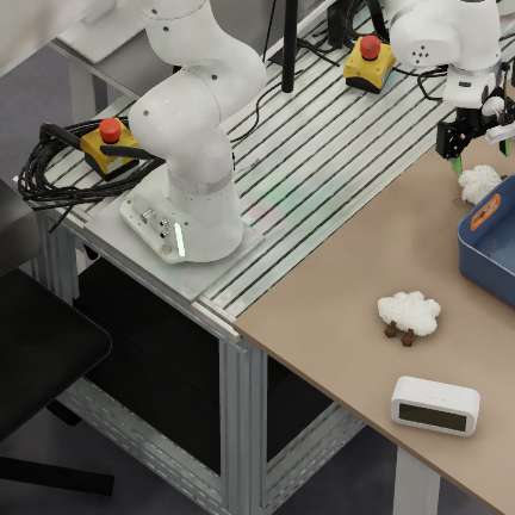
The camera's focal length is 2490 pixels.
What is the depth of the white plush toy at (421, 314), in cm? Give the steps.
Actual size ≈ 9.1 cm
Opposite edges: (388, 324), (440, 309)
Size in the image = √((440 - 388)² + (324 - 309)²) = 54 px
Depth = focal length · actual size / size in the image = 2490 · 9.1 / 54 = 419.6 cm
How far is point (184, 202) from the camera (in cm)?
422.0
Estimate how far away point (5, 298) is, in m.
4.614
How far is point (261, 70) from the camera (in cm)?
411.1
